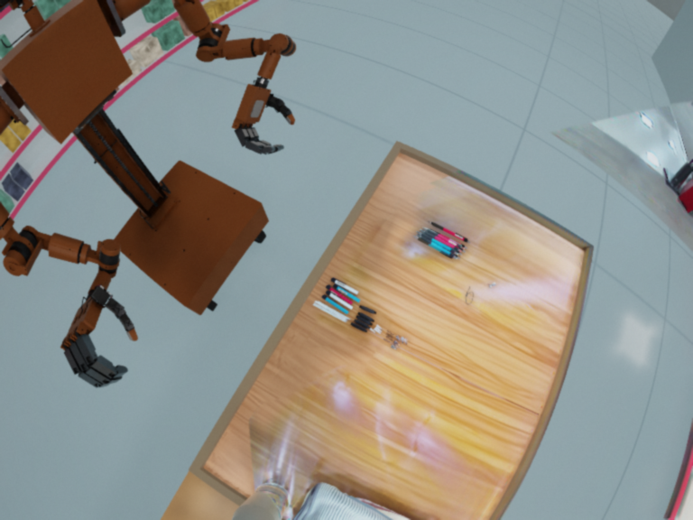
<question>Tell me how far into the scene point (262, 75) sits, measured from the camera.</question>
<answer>approximately 90.9 centimetres</answer>
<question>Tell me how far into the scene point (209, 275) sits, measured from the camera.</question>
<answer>approximately 132.9 centimetres</answer>
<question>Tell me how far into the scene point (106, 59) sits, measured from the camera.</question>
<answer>approximately 60.6 centimetres</answer>
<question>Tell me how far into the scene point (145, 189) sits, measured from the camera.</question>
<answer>approximately 131.0 centimetres</answer>
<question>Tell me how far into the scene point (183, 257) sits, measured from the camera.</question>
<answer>approximately 135.1 centimetres</answer>
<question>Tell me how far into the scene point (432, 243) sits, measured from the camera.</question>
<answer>approximately 93.8 centimetres</answer>
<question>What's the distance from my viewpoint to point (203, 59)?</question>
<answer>approximately 95.1 centimetres</answer>
